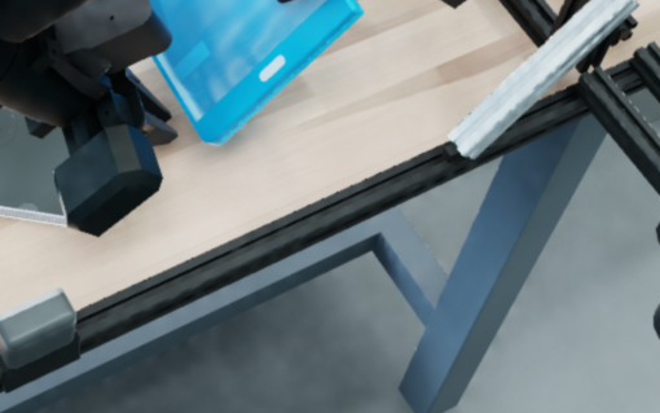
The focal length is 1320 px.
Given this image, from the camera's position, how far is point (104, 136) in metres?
0.773

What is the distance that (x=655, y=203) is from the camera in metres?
1.861

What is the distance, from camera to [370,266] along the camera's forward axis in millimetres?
1738

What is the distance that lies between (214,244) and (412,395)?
810 millimetres

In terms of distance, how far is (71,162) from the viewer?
78.3 centimetres

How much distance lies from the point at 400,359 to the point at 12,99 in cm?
97.6

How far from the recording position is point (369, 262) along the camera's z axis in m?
1.741

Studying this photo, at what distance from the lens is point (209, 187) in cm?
87.4

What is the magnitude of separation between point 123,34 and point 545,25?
34.8cm

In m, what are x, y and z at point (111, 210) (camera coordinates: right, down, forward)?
(-0.126, 0.002, 0.775)

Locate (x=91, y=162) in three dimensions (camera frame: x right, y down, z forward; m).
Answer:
(-0.138, -0.026, 0.773)

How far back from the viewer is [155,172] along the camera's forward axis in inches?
30.39

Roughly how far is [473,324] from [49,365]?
0.688m

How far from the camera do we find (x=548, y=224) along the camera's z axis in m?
1.268

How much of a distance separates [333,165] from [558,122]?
17.9cm

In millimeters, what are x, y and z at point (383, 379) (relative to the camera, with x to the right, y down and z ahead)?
(67, 216, 1652)

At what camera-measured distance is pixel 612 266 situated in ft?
5.886
